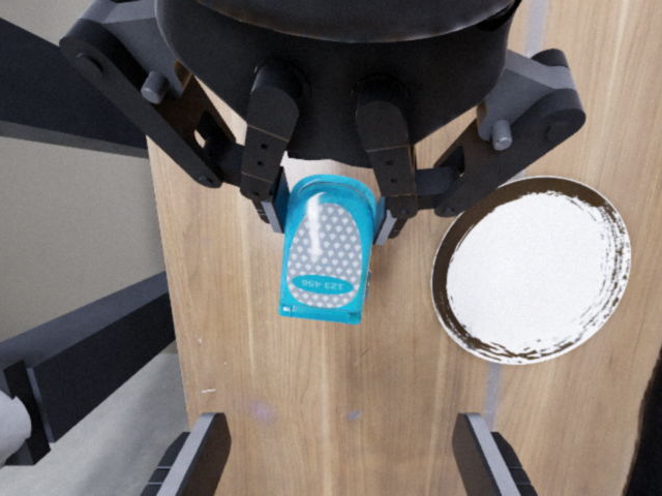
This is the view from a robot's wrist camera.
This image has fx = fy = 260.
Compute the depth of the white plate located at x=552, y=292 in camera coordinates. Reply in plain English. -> Maybe 0.347 meters.
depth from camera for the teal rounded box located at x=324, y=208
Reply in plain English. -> About 0.143 meters from the camera.
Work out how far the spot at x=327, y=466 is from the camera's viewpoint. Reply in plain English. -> Estimated at 0.441 meters.
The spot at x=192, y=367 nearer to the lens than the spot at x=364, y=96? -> No.
